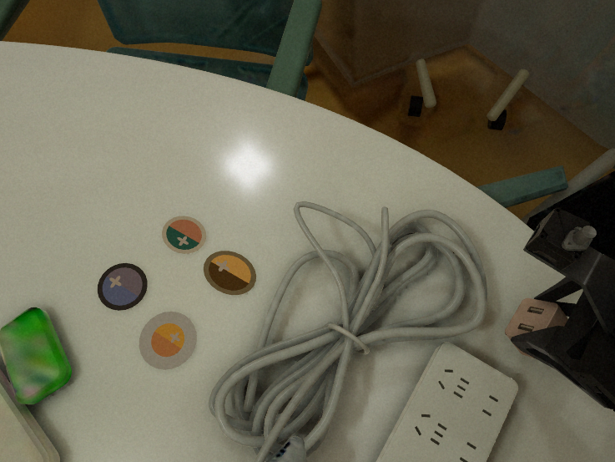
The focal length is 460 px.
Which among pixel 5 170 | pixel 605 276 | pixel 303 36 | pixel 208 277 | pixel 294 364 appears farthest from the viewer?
pixel 303 36

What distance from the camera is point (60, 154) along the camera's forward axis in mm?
534

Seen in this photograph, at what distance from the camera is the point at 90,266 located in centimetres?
47.4

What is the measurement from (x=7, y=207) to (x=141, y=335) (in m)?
0.225

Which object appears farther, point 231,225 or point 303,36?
point 303,36

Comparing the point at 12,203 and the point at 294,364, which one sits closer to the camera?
the point at 294,364

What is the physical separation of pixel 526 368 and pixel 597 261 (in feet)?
0.546

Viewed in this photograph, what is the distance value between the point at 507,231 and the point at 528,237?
21 millimetres

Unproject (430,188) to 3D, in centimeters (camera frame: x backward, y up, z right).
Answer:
(-48.7, 4.5, 13.0)

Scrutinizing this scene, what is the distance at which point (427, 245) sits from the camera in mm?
450

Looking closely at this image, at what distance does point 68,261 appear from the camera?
47.8 cm

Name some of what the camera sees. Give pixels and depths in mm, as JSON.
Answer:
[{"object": "round token", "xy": [228, 277], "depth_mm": 458}, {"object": "grey cable coil", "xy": [381, 265], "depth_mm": 395}, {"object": "small green block", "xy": [34, 365], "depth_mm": 418}, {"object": "white power strip", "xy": [436, 438], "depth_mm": 361}]

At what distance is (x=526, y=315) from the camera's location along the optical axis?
381 millimetres

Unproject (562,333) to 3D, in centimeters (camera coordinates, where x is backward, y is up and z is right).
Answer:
(-30.0, -6.7, 16.7)

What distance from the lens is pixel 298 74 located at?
0.685 metres

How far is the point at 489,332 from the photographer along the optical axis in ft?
1.384

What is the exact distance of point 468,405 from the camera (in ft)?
1.210

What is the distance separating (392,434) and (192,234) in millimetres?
271
